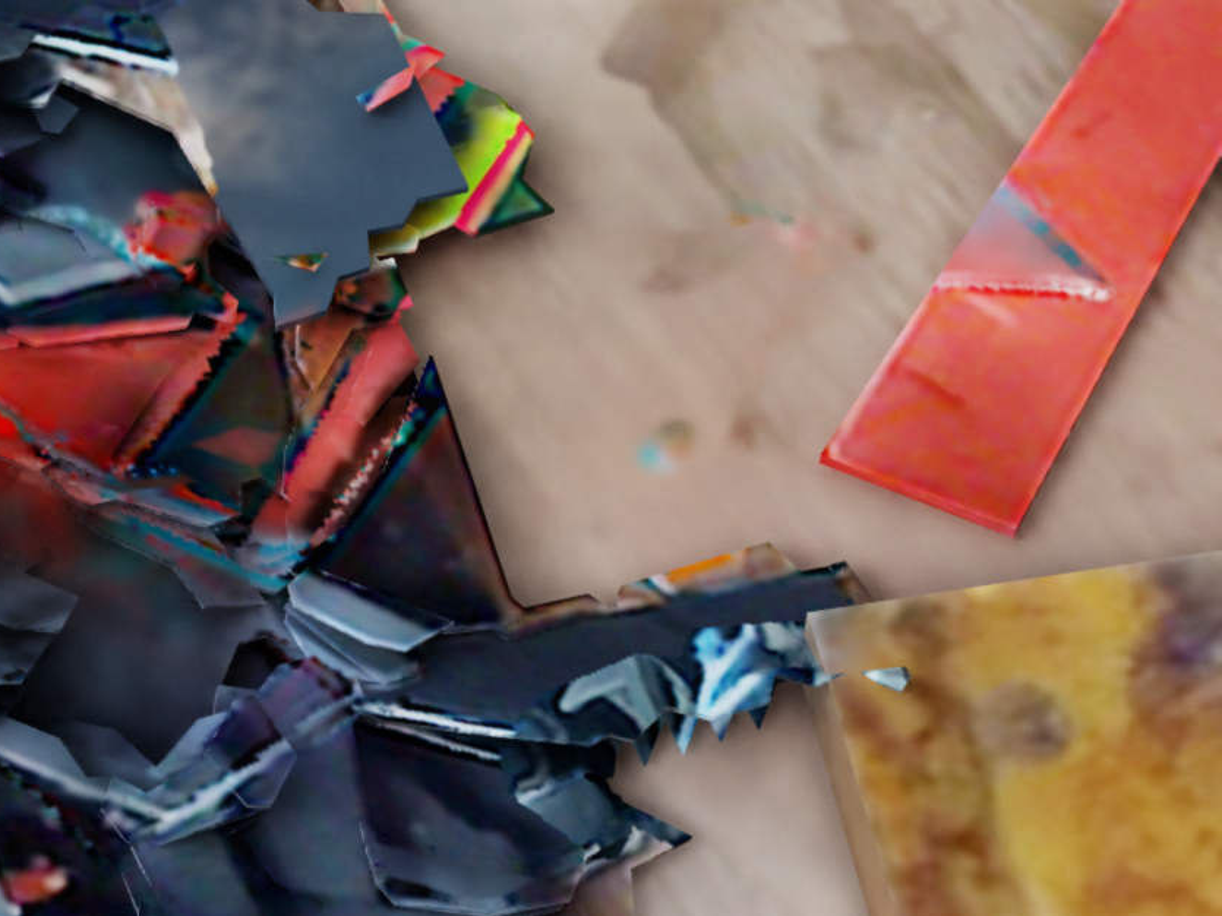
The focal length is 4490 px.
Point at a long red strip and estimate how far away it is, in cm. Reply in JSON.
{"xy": [1152, 138], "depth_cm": 56.0}
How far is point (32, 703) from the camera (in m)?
0.499
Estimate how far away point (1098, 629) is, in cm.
50.6
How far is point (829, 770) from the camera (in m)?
0.506
